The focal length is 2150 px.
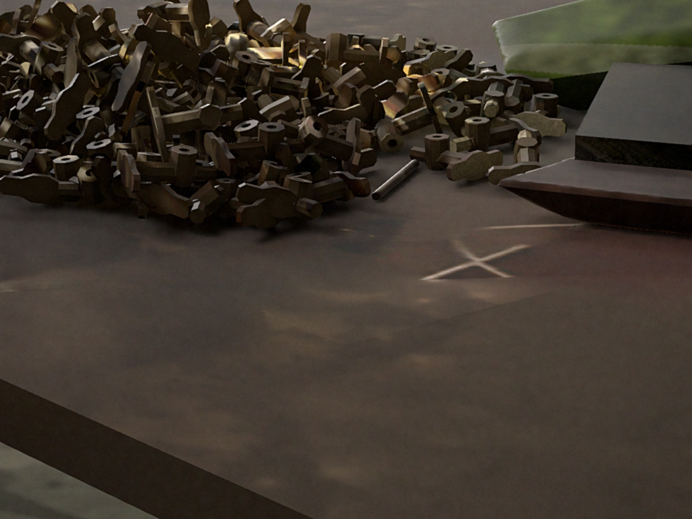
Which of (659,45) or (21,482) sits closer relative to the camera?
(659,45)

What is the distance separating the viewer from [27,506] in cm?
269.1

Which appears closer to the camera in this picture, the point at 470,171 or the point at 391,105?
the point at 470,171

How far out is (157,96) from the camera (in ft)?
3.90

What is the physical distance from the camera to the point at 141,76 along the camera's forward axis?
1.19 meters

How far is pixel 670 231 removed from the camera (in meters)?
1.10

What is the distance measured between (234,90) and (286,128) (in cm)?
12.3

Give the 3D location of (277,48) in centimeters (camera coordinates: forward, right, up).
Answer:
(129.2, -4.1, 12.7)

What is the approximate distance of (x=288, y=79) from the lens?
1.27 m

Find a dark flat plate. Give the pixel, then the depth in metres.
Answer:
(663, 208), 1.088 metres

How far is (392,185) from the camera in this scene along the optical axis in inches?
46.42

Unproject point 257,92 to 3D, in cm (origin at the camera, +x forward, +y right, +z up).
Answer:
(124.8, -5.2, 9.7)

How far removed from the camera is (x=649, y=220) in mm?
1094

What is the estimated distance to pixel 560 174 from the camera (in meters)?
1.13

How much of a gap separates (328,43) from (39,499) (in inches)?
59.30

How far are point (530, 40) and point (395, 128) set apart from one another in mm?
152

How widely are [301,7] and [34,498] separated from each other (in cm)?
148.6
